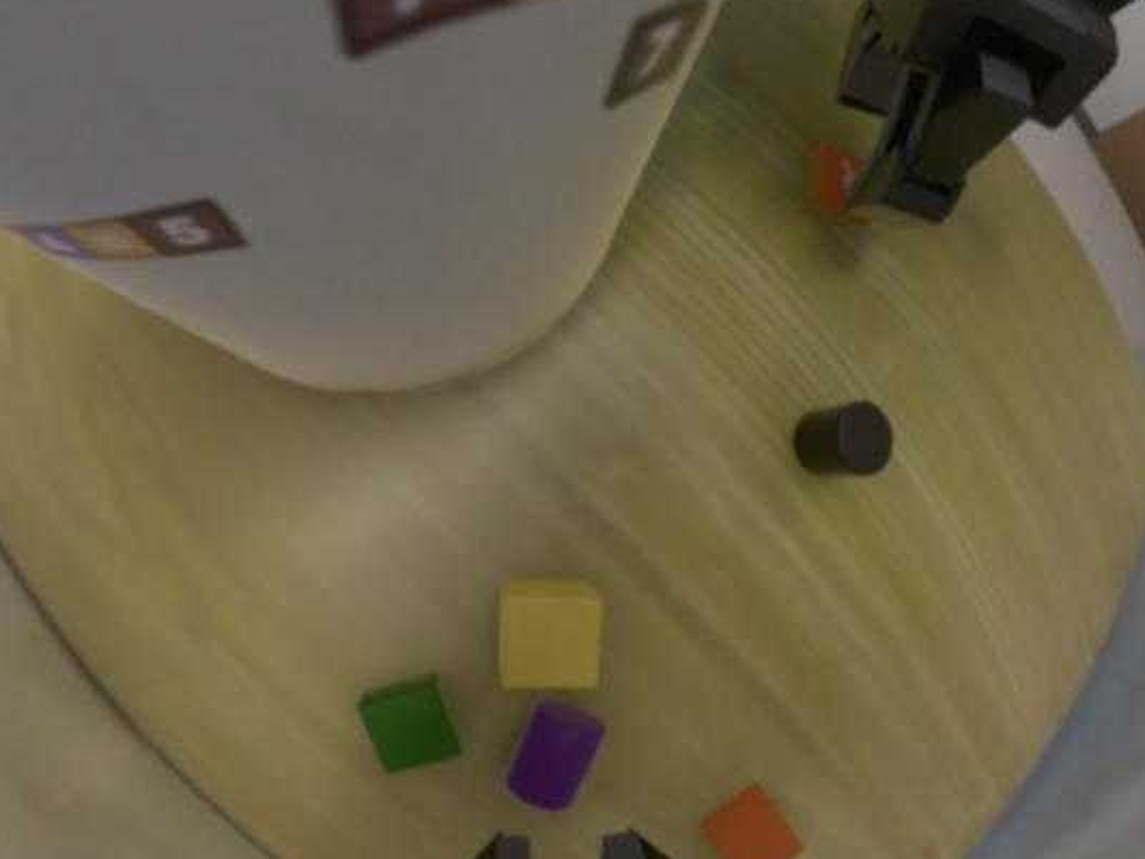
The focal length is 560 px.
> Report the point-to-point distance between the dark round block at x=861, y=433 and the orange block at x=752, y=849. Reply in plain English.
Approximately 6.9 inches.
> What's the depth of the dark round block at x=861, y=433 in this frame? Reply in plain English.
It's 6.7 inches away.
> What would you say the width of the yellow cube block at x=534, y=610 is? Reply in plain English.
Around 1.2 inches across.
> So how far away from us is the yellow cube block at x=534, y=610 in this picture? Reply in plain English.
Depth: 6.7 inches.
